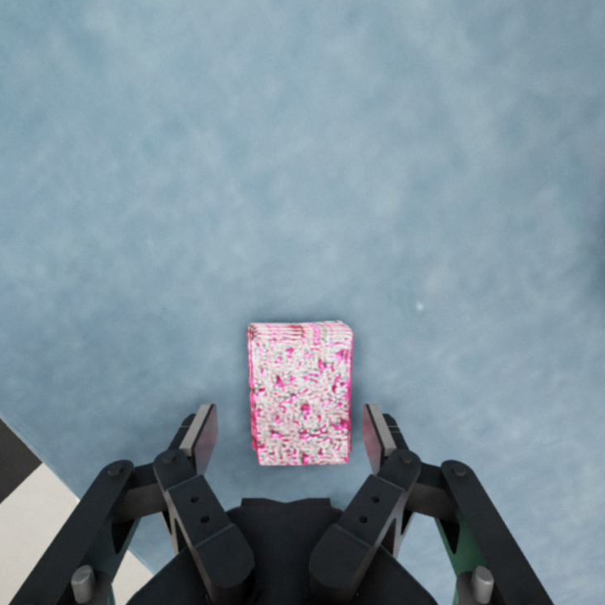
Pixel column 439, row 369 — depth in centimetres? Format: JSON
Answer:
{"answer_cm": 21.1}
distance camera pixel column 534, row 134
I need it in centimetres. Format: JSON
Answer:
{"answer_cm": 17.7}
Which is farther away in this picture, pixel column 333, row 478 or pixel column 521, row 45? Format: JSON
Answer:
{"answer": "pixel column 333, row 478"}
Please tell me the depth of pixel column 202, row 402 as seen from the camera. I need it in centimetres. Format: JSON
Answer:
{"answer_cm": 21.5}
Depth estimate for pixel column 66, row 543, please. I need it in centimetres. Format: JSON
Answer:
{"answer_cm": 9.5}
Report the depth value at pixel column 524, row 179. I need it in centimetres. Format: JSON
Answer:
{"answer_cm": 18.3}
